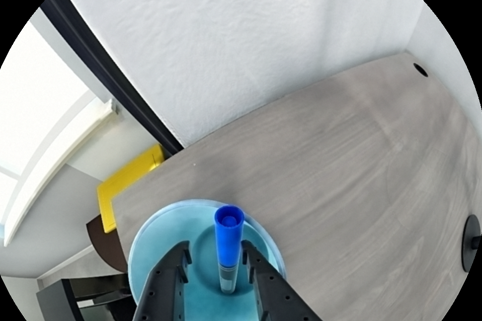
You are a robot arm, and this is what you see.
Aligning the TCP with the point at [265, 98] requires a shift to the right.
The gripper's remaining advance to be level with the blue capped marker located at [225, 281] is 1.9 centimetres.
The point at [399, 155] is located 29.3 centimetres from the end effector's fingertips.
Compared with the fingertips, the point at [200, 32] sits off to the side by 1.2 centimetres left.
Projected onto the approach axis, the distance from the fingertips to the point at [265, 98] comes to 22.7 centimetres.
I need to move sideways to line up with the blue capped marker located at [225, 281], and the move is 0.8 centimetres right.
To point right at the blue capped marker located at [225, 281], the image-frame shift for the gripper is down.
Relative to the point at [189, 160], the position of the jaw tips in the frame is lower.
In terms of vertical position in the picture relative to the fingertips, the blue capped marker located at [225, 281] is further down.
